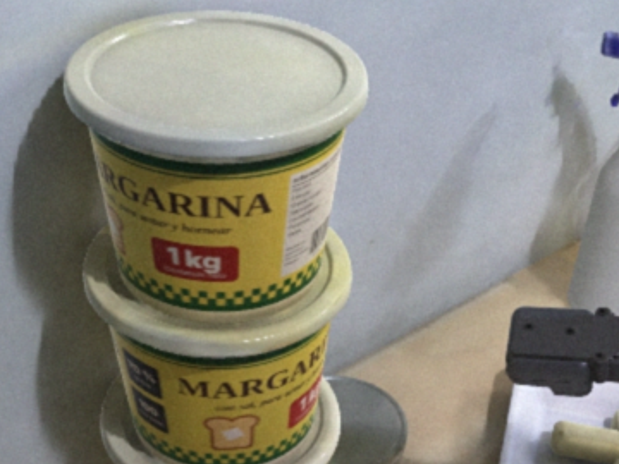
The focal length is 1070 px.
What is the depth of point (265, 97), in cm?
47.7
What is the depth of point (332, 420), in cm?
62.1
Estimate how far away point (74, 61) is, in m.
0.498
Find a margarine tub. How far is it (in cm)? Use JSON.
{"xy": [188, 158], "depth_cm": 45.1}
